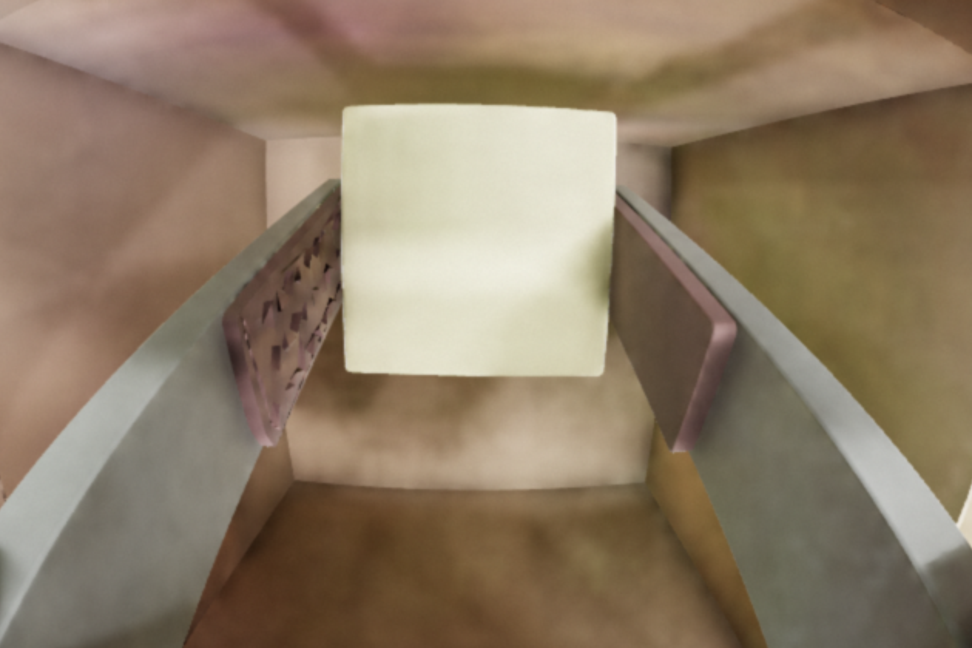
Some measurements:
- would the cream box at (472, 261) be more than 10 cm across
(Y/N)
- N.
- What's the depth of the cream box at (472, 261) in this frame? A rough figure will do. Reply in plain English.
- The cream box at (472, 261) has a depth from the camera of 8 cm.
